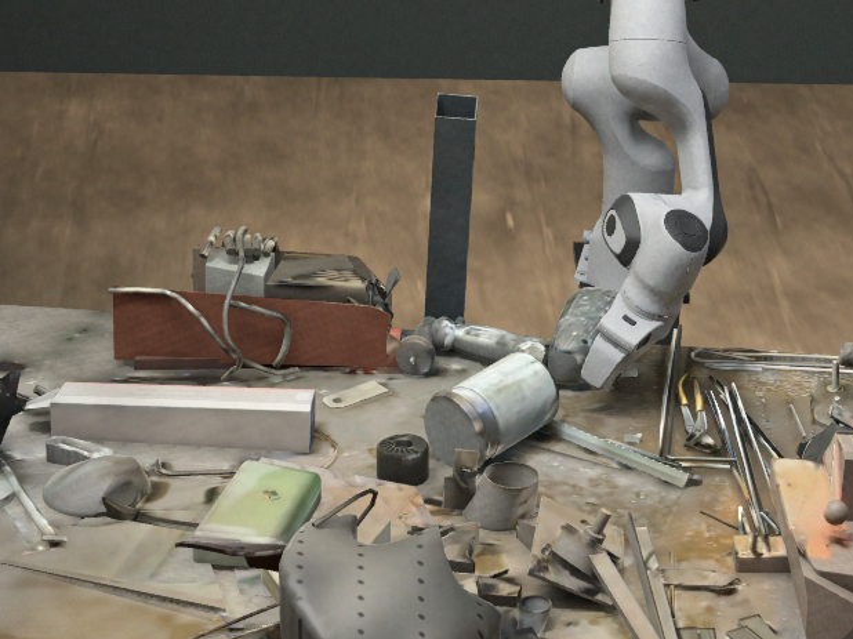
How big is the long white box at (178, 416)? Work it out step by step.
Physical span ≈ 35.8 cm
Endpoints: (51, 412), (314, 421)
Apparent span = √((314 - 51)² + (421 - 412)²) = 263 px
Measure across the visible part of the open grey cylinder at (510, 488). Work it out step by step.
Physical span ≈ 10.1 cm
Endpoints: (489, 529), (524, 463)
Apparent span = √((524 - 489)² + (529 - 463)²) = 75 px
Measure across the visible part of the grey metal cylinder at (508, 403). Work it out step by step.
Physical span ≈ 19.6 cm
Endpoints: (429, 444), (554, 380)
Apparent span = √((554 - 429)² + (444 - 380)²) = 140 px
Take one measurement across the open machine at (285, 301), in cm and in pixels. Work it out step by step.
Physical span ≈ 39.9 cm
Endpoints: (113, 306), (391, 299)
Apparent span = √((391 - 113)² + (306 - 299)²) = 278 px
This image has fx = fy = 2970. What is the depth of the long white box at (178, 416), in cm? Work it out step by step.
Distance = focal length · physical span / apparent span = 2970 · 35.8 / 263 = 404.3 cm
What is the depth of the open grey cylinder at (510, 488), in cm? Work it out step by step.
Distance = focal length · physical span / apparent span = 2970 · 10.1 / 75 = 400.0 cm
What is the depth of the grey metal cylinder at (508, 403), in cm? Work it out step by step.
Distance = focal length · physical span / apparent span = 2970 · 19.6 / 140 = 415.8 cm
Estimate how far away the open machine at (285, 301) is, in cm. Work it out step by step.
Distance = focal length · physical span / apparent span = 2970 · 39.9 / 278 = 426.3 cm
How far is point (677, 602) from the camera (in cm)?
372.0
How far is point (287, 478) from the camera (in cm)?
387.1
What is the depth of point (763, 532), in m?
3.881
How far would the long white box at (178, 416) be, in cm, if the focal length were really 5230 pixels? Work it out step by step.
Distance = focal length · physical span / apparent span = 5230 · 35.8 / 263 = 711.9 cm
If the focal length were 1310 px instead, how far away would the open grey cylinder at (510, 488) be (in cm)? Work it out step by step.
Distance = focal length · physical span / apparent span = 1310 · 10.1 / 75 = 176.4 cm
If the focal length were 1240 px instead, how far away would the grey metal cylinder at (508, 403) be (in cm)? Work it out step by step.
Distance = focal length · physical span / apparent span = 1240 · 19.6 / 140 = 173.6 cm
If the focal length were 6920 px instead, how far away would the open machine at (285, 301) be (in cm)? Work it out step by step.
Distance = focal length · physical span / apparent span = 6920 · 39.9 / 278 = 993.2 cm
